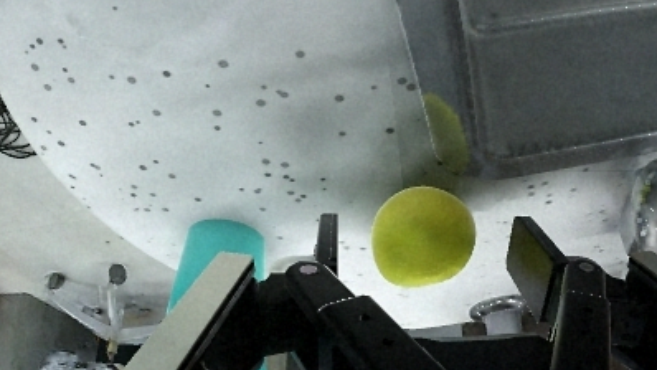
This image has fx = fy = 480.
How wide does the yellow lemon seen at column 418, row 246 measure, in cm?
I'd put it at 3.7 cm.

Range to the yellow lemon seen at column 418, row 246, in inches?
It's roughly 6.2 in from the lens.

